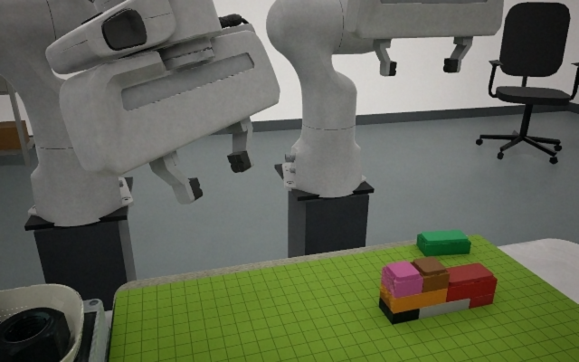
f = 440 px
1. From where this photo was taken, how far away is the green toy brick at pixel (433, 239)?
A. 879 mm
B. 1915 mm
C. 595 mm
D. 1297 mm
C
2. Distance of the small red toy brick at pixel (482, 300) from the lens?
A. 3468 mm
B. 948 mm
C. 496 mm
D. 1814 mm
C
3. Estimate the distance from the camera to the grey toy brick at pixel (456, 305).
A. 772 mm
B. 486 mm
B
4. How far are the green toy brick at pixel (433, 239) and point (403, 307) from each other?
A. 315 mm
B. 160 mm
B
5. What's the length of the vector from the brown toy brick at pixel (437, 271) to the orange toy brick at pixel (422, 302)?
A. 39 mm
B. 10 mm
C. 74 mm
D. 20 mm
A
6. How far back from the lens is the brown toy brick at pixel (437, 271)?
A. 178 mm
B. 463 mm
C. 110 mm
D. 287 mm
B
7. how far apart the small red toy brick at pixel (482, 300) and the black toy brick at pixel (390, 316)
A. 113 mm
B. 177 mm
A
